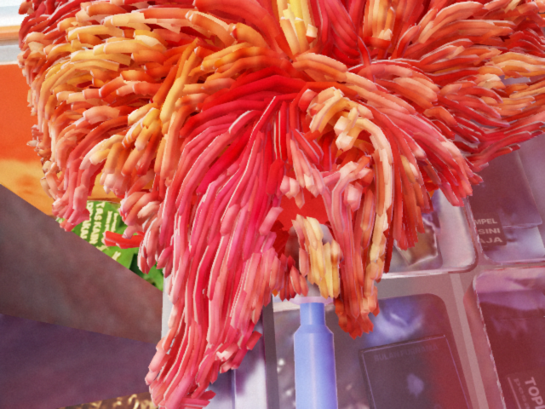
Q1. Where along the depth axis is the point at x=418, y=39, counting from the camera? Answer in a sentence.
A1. The camera sees the point at x=418, y=39 at a depth of 78 mm.

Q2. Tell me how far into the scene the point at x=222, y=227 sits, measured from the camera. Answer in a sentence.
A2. From the viewpoint of this photo, the point at x=222, y=227 is 73 mm away.

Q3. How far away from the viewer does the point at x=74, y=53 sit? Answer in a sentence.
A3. Looking through the camera, the point at x=74, y=53 is about 79 mm away.

